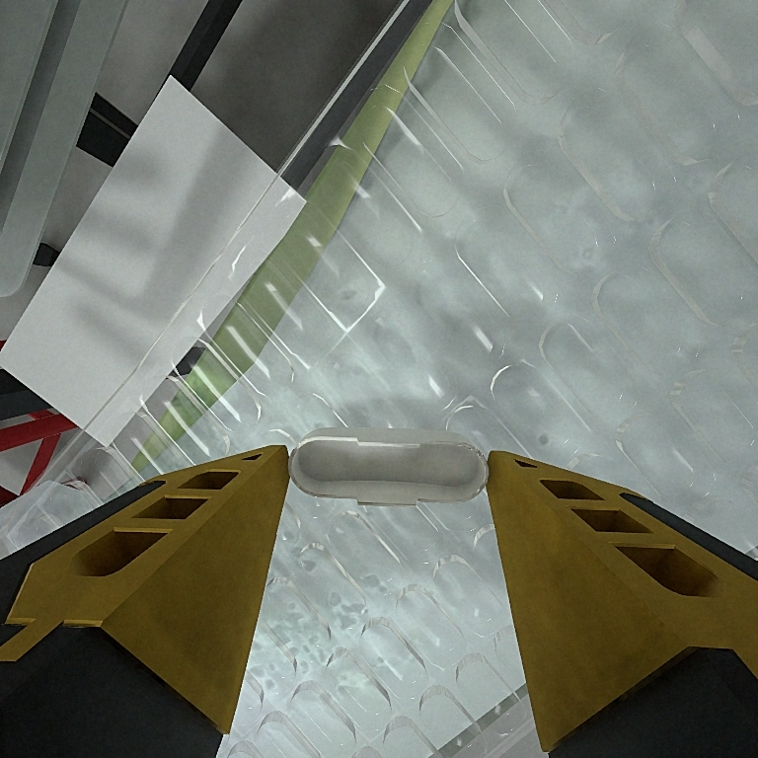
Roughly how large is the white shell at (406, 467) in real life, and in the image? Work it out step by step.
True size ≈ 7.0 cm
Opposite edges: (288, 462), (488, 472)
Size in the image = √((488 − 288)² + (472 − 462)²) = 200 px
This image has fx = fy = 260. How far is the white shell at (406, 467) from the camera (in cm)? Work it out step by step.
Distance = focal length × true size / size in the image = 260 × 7.0 / 200 = 9.1 cm
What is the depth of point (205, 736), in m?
0.053
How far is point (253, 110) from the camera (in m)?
0.544
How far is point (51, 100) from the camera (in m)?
0.100
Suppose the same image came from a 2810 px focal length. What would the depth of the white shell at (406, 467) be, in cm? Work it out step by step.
Distance = focal length × true size / size in the image = 2810 × 7.0 / 200 = 98.3 cm
